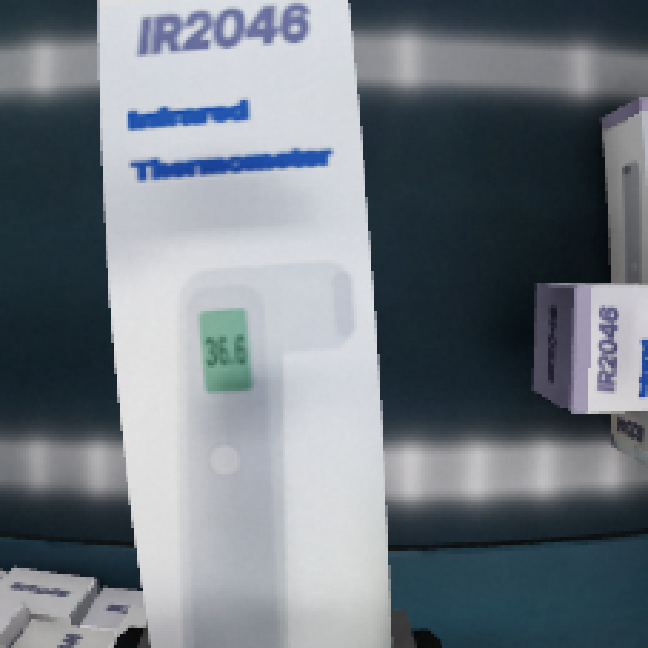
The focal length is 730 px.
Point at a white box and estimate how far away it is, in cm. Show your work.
Location: (221, 352)
Opposite edges: (117, 386), (376, 367)
Span in the image = sqrt((376 - 117)^2 + (386 - 367)^2) = 260 px
True span ≈ 4.7 cm
Depth = focal length * true span / span in the image = 730 * 4.7 / 260 = 13.2 cm
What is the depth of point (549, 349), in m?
0.279
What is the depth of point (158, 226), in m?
0.128
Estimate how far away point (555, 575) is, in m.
0.343
